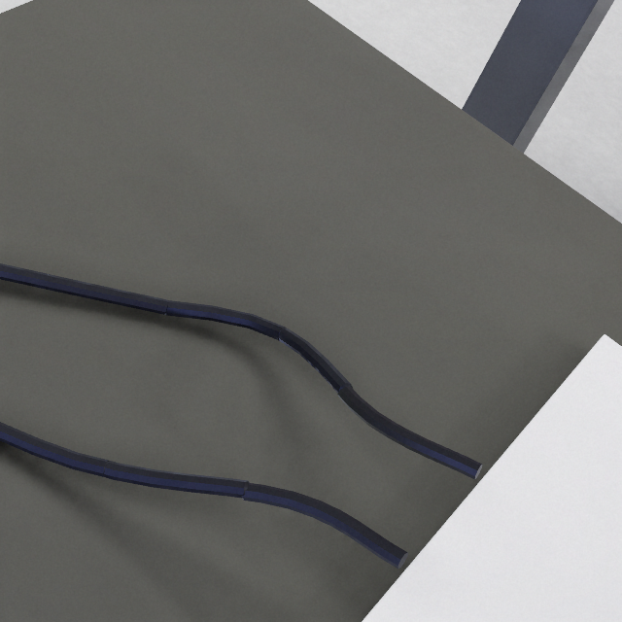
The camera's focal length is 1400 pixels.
Of the spot at <588, 385> and the spot at <501, 54>, which one is farther from the camera?
[A] the spot at <588, 385>
[B] the spot at <501, 54>

[B] the spot at <501, 54>

Please report how much more distance separates the camera from the spot at <496, 57> than from the spot at <559, 429>.
[A] 162 centimeters
[B] 45 centimeters
[C] 24 centimeters
[D] 85 centimeters

[D] 85 centimeters

The spot at <549, 526> — depth?
[A] 21 centimeters
[B] 6 centimeters
[C] 39 centimeters
[D] 12 centimeters

[C] 39 centimeters

What is the direct line distance between the spot at <398, 28> and the spot at <588, 385>?
[A] 239 centimeters
[B] 156 centimeters

[B] 156 centimeters

